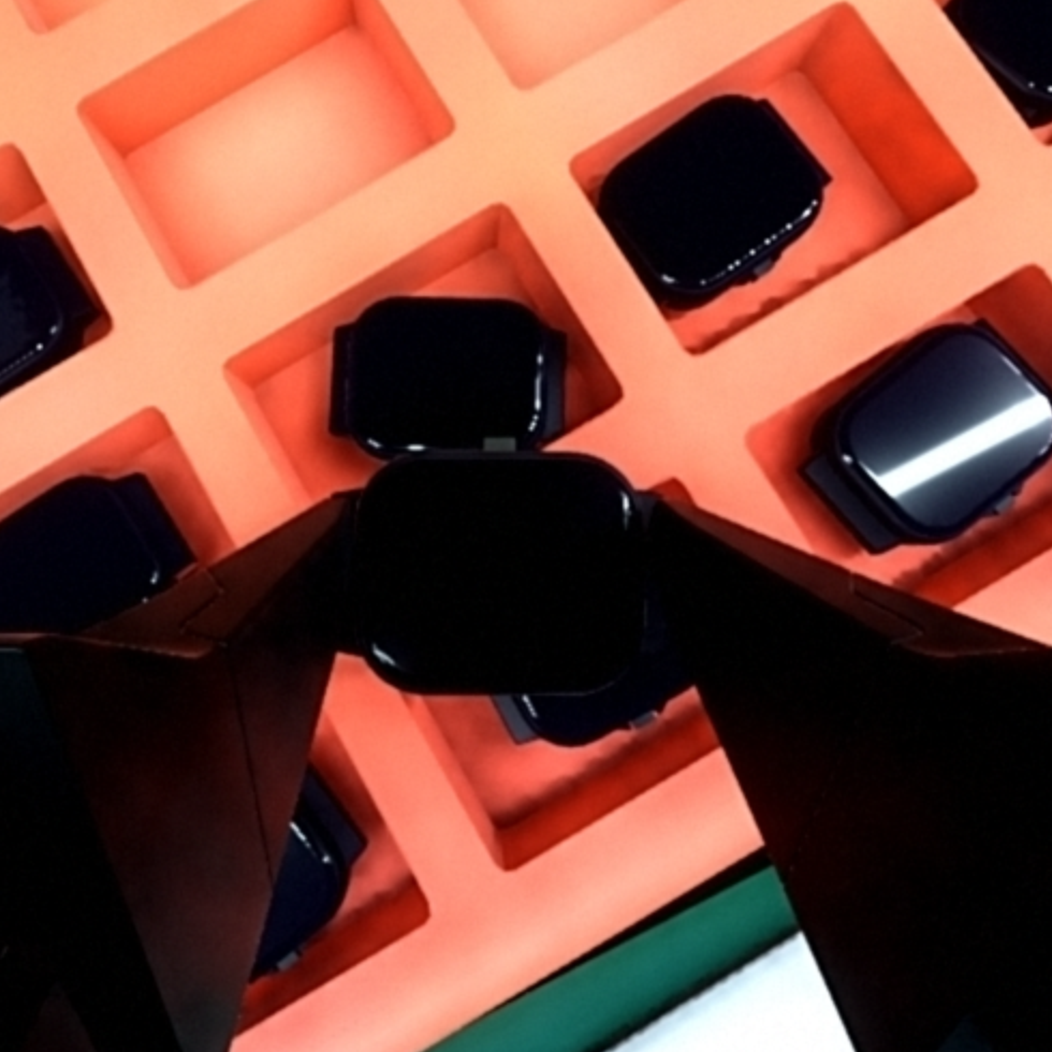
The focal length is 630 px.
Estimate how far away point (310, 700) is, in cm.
8.4
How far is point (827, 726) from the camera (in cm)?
6.7
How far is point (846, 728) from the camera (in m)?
0.06
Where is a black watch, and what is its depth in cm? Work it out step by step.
Location: (640, 634)
Endpoints: (498, 438), (498, 695)
Span in the image = 695 - 438 = 257 px
Actual span ≈ 4.5 cm
Depth = focal length × actual span / span in the image = 630 × 4.5 / 257 = 11.0 cm
